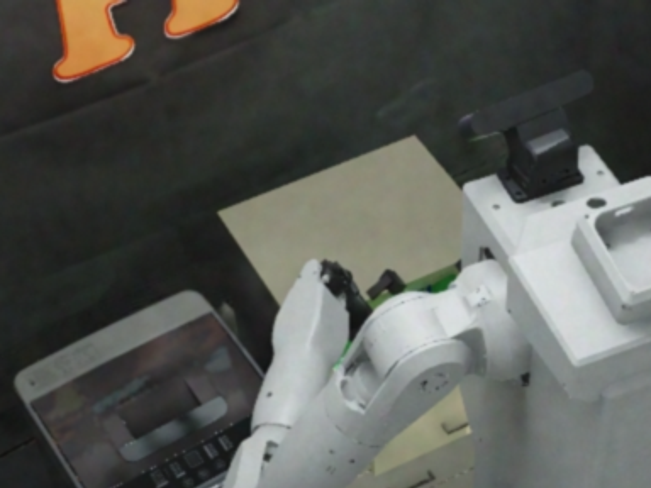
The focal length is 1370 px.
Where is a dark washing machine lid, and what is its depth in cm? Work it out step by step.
Pixel: (92, 414)
Edge pixels: (61, 451), (243, 356)
Size in pixels = √((243 − 61)² + (451 − 356)²) = 205 px
True size ≈ 41.1 cm
Depth = focal length × true size ÷ size in pixels = 1370 × 41.1 ÷ 205 = 274.7 cm
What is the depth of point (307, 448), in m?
1.83
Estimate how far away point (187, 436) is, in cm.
267.8
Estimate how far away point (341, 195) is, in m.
2.71
